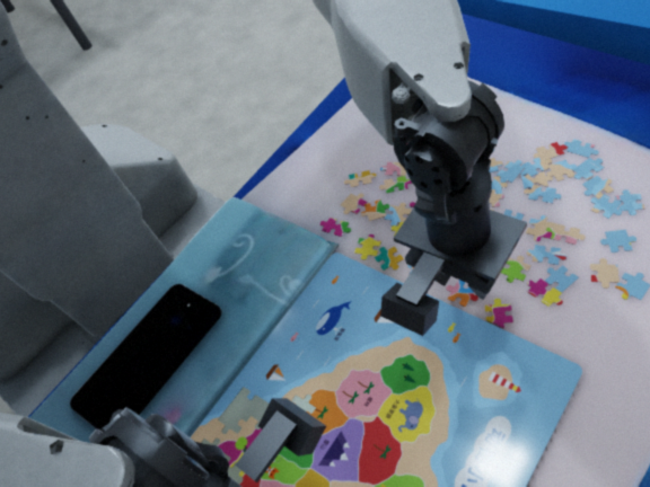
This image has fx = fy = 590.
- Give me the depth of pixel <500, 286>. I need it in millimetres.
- 622 mm.
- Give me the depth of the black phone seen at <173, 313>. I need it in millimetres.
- 674 mm.
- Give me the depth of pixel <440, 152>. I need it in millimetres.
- 412 mm.
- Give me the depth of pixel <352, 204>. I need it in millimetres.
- 734 mm.
